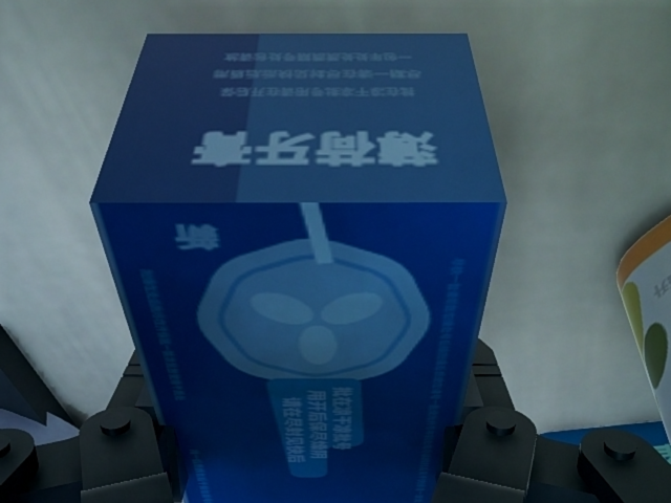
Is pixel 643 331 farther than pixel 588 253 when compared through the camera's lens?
No

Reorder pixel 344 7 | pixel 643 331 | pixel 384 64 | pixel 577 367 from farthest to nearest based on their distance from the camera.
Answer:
pixel 577 367 > pixel 643 331 > pixel 344 7 > pixel 384 64

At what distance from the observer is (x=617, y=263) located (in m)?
0.24

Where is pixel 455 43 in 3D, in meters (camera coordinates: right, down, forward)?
(0.020, -0.035, 0.125)

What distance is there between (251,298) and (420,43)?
0.168 feet

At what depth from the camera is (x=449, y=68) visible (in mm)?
120

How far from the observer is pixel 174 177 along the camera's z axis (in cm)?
10.1

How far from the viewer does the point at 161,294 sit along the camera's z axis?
4.36 inches

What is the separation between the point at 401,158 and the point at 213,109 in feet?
0.10

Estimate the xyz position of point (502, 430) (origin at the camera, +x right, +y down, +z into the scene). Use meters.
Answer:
(0.028, 0.030, 0.125)

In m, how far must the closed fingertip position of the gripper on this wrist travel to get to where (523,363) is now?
0.14

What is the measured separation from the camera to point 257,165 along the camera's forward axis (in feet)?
0.34

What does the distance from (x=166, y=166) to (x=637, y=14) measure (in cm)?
13.3

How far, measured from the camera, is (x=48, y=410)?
0.30m

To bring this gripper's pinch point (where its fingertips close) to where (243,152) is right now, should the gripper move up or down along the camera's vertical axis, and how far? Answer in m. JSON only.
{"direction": "up", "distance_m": 0.038}

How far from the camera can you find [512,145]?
21.1cm

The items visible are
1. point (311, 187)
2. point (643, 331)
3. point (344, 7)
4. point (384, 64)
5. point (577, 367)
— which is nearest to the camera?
point (311, 187)

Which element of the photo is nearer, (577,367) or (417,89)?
(417,89)

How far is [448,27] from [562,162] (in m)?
0.06

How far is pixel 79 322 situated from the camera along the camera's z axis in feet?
0.89

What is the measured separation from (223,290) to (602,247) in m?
0.17

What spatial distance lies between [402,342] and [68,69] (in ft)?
0.41

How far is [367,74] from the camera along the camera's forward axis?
119 millimetres

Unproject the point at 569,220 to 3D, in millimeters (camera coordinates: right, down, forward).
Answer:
(72, -10, 232)

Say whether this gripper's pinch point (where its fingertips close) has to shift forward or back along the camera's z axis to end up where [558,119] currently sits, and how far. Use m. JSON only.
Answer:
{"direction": "forward", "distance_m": 0.036}

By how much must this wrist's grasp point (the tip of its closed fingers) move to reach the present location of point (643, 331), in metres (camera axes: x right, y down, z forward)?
(0.092, -0.002, 0.046)

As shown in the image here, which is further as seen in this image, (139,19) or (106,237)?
(139,19)
